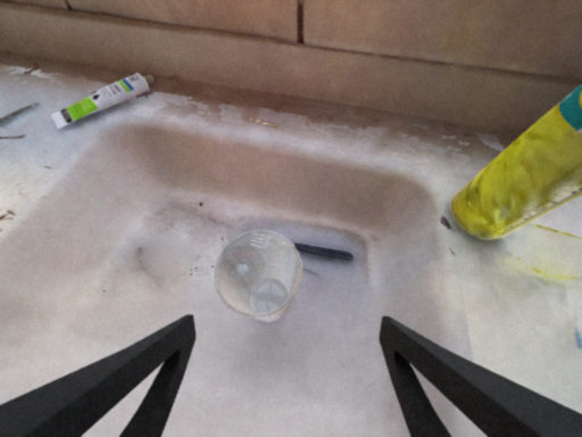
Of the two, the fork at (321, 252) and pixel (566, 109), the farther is the fork at (321, 252).
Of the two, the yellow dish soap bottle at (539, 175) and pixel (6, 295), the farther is pixel (6, 295).
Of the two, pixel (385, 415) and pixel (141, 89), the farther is pixel (141, 89).
